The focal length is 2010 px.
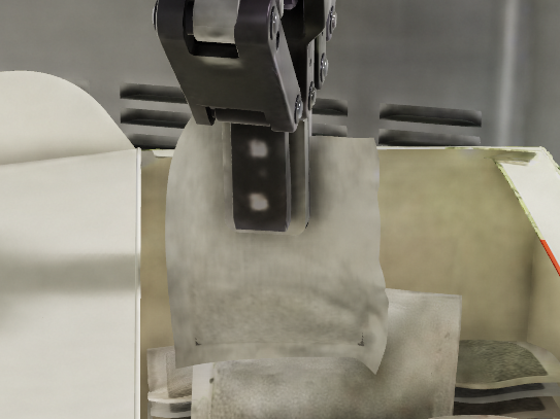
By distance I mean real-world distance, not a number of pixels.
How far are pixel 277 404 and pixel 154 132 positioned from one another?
212 mm

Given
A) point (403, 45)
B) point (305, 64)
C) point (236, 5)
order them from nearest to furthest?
point (236, 5) < point (305, 64) < point (403, 45)

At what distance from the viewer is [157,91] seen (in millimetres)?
770

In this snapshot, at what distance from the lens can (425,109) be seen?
74.9 centimetres

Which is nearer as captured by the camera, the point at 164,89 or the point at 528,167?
the point at 528,167

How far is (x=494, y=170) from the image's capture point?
2.136ft

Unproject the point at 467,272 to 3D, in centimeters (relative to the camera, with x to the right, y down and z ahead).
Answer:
(6.2, 2.1, 66.5)

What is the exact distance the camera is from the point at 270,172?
1.698 ft

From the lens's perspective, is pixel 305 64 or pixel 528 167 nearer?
pixel 305 64

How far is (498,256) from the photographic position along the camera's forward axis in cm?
66.3

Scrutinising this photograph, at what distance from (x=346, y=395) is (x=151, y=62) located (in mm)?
221

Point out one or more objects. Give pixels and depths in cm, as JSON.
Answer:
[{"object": "tea bag", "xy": [528, 365], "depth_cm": 61.1}]

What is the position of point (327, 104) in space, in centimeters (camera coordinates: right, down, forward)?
(1.8, -4.0, 75.8)

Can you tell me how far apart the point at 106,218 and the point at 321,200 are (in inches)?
3.09

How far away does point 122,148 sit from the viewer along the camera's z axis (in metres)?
0.642

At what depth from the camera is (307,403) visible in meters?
0.581

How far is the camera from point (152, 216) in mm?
651

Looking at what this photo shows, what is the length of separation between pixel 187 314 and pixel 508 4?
222 mm
